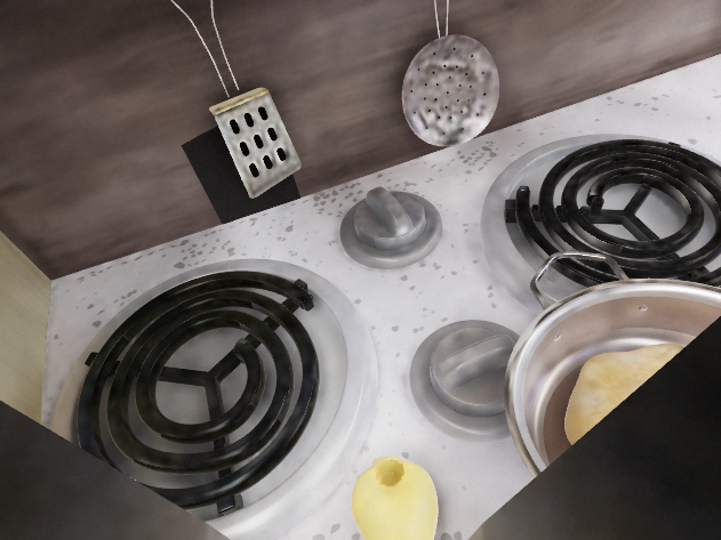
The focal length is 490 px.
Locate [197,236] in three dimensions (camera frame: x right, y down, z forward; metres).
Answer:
(-0.091, -0.018, 0.276)

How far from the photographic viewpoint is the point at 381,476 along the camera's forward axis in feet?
0.550

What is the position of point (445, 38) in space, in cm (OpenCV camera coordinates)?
(4.1, -11.1, 23.5)

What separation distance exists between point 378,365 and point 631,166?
16.3 centimetres

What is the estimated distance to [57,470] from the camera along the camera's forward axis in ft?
0.113

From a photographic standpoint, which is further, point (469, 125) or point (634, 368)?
point (469, 125)

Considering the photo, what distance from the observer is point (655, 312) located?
0.179 metres

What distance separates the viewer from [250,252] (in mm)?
262

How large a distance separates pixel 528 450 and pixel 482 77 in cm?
18.7

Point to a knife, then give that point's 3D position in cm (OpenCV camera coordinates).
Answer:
[409, 515], at (1.5, 7.7, 15.0)

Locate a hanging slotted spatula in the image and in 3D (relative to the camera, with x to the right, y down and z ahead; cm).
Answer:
(246, 133), at (-5.2, -6.3, 22.7)

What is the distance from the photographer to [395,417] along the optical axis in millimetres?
192

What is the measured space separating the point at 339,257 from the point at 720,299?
0.161m

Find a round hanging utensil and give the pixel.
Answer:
(430,120)

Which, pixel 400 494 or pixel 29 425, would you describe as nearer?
pixel 29 425

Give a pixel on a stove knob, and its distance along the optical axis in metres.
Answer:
(405,216), 0.236 metres

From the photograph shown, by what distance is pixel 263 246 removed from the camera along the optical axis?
0.264 metres

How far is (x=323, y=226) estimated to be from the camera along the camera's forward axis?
0.877ft

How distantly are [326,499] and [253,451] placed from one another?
32mm

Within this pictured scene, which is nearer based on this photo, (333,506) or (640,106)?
(333,506)

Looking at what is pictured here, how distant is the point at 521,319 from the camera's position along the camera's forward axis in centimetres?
21.2
